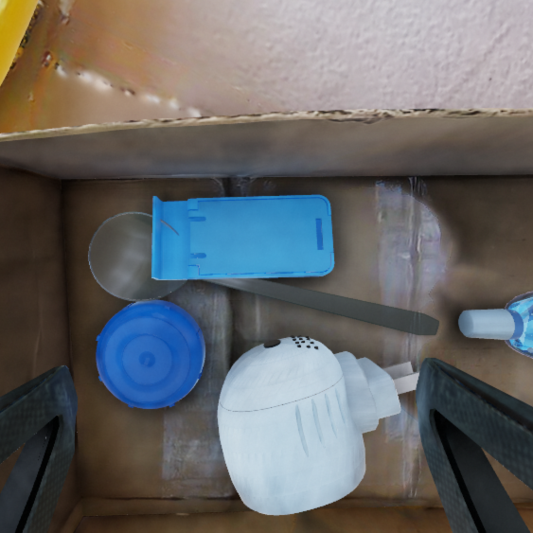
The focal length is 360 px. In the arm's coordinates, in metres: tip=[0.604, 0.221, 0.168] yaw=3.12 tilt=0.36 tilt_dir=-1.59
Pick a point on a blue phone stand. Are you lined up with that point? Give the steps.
Blue phone stand: pixel (255, 222)
Where the gripper would land: (242, 314)
Offset right in the picture: about 0.007 m
Offset up in the picture: about 0.043 m
Picture right, in the arm's axes = (cos(yaw), sin(yaw)) = (cos(3.12), sin(3.12)) = (-1.000, 0.022)
Picture up, in the arm's axes = (-sin(yaw), cos(yaw)) = (-0.022, -1.000)
Move = offset right * picture right + offset up * picture up = 0.007 * (-1.000, 0.022) + 0.043 * (-0.022, -1.000) = (-0.008, -0.043) m
Goal = tip + move = (0.604, 0.221) + (-0.008, -0.043) = (0.596, 0.178) m
Distance to move = sqrt((-0.008)^2 + (-0.043)^2) = 0.044 m
Lined up (within 0.02 m)? 0.044 >= 0.02, so no
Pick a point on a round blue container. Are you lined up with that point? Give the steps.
Round blue container: pixel (131, 360)
Where the gripper would land: (242, 314)
Offset right in the picture: about -0.050 m
Offset up in the picture: about -0.016 m
Picture right, in the arm's axes = (cos(yaw), sin(yaw)) = (cos(3.12), sin(3.12)) = (-1.000, 0.022)
Picture up, in the arm's axes = (-sin(yaw), cos(yaw)) = (-0.022, -1.000)
Move = offset right * picture right + offset up * picture up = -0.050 * (-1.000, 0.022) + (-0.016) * (-0.022, -1.000) = (0.050, 0.015) m
Goal = tip + move = (0.604, 0.221) + (0.050, 0.015) = (0.654, 0.236) m
Distance to move = sqrt(0.050^2 + 0.015^2) = 0.052 m
Lined up (within 0.02 m)? 0.052 >= 0.02, so no
